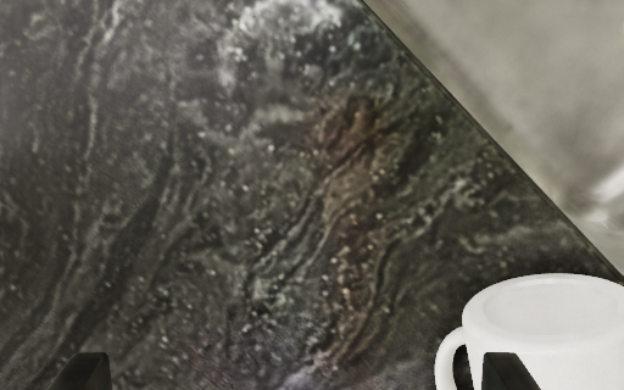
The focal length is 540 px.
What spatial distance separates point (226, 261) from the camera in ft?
0.911

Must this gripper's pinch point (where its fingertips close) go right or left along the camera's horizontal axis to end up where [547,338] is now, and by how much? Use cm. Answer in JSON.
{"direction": "right", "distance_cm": 9.1}

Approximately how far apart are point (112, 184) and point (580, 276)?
0.745ft

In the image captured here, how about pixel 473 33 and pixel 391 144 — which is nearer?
pixel 391 144

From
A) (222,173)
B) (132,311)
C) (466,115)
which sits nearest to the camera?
(466,115)

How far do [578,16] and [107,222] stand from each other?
1.063 feet

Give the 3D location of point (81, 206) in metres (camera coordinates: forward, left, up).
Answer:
(0.281, 0.119, -0.006)

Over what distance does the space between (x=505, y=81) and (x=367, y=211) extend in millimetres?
178

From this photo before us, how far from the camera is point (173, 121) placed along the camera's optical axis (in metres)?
0.264

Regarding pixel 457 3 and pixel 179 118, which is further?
pixel 457 3

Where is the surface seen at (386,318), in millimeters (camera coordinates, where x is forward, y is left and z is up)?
(273, -38, -62)

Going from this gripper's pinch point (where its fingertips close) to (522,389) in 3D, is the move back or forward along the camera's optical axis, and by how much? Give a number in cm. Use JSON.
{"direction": "back", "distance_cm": 3.0}

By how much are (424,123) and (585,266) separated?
10.1 cm

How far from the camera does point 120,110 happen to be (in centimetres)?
26.6

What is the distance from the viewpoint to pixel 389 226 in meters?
0.262

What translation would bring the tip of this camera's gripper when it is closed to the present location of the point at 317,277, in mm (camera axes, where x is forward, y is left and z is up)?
(134, -7, 1)

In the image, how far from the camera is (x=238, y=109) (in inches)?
10.18

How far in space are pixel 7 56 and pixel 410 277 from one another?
0.740 ft

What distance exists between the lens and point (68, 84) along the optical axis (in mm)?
267

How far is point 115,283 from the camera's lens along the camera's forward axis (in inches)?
11.38

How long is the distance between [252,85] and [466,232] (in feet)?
0.400

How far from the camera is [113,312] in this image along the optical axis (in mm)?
293

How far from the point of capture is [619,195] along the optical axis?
14.69 inches

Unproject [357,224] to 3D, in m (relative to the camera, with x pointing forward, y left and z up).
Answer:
(0.264, -0.022, -0.014)

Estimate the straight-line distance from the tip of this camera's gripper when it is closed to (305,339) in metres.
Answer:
0.147

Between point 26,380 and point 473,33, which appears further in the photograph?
point 473,33

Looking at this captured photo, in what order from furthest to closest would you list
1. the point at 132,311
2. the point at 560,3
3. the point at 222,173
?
the point at 560,3 → the point at 132,311 → the point at 222,173
